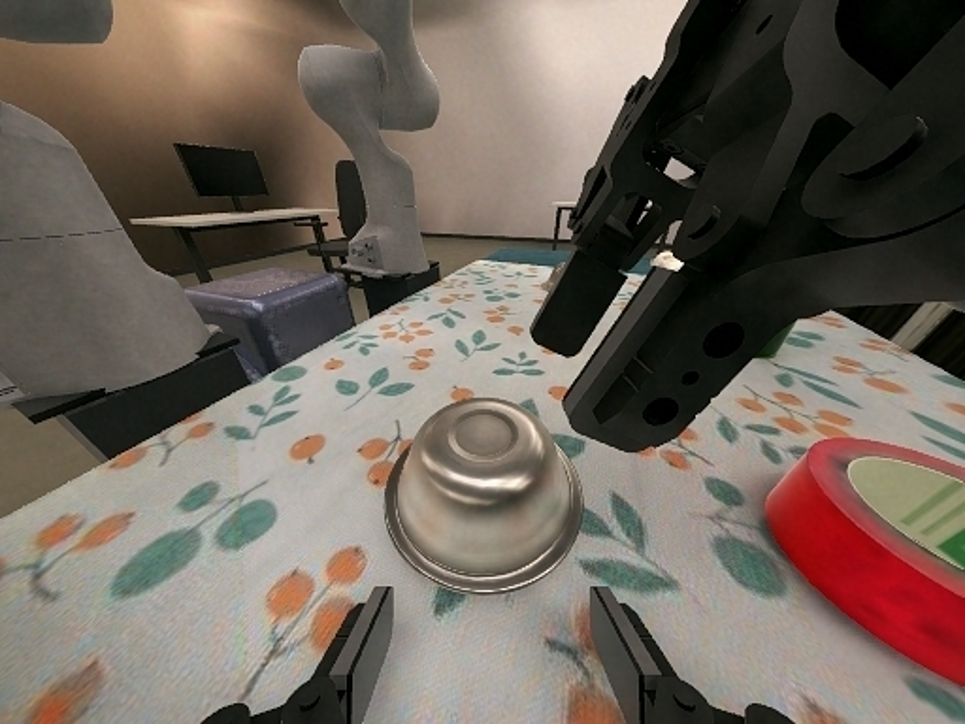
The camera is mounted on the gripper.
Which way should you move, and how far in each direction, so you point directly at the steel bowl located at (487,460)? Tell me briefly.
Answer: Move the gripper 0.0 inches left and 1.9 inches up.
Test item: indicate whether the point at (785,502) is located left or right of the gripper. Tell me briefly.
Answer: Right, I think.
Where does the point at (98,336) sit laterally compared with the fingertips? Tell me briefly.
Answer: 14.7 inches left or so.
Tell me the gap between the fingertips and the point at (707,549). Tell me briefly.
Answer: 5.1 inches away.
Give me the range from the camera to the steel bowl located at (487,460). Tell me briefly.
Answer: The camera is 6.2 inches from the steel bowl located at (487,460).
